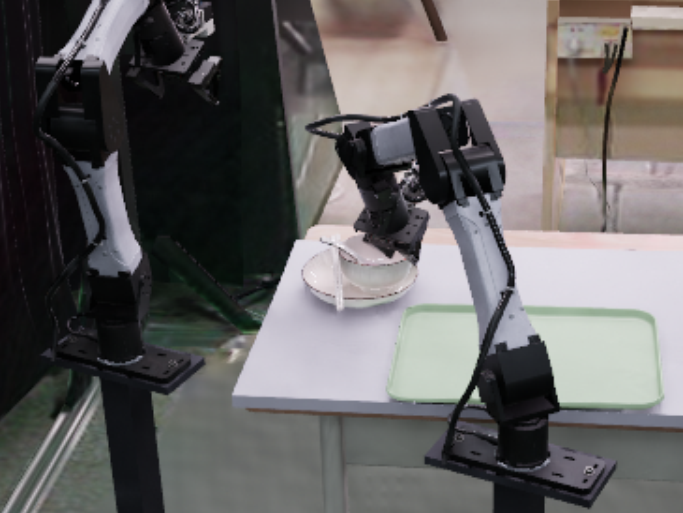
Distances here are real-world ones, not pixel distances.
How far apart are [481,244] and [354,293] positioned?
0.507 meters

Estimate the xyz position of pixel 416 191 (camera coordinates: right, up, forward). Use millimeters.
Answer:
(111, 96, 2228)

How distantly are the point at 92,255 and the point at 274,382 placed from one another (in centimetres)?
30.8

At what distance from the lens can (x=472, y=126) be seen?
1.880 m

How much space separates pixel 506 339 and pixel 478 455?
0.162 m

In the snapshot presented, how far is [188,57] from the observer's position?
85.84 inches

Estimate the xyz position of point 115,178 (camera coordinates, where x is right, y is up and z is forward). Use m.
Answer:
(-0.305, 0.104, 2.020)

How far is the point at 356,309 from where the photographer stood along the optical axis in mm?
2290

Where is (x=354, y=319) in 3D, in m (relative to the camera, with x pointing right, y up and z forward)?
(0.020, -0.095, 2.264)

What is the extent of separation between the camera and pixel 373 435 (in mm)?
2620

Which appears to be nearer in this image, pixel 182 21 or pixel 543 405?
pixel 543 405

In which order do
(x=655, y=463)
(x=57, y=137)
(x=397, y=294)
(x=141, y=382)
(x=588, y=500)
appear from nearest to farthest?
(x=588, y=500) < (x=57, y=137) < (x=141, y=382) < (x=397, y=294) < (x=655, y=463)

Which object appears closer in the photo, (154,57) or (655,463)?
(154,57)

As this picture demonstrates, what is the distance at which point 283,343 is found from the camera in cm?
220.6

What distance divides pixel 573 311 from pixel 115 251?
0.687 metres

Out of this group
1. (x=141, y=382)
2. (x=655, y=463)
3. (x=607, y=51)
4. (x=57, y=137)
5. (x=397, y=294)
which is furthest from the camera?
(x=607, y=51)

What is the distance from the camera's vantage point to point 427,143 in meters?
1.854

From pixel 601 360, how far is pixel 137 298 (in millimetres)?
660

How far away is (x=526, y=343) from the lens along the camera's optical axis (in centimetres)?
183.6

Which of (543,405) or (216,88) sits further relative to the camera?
(216,88)

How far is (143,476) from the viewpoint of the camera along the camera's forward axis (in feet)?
7.322

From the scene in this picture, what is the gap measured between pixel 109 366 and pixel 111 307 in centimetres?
8.2

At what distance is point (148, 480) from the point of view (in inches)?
88.48
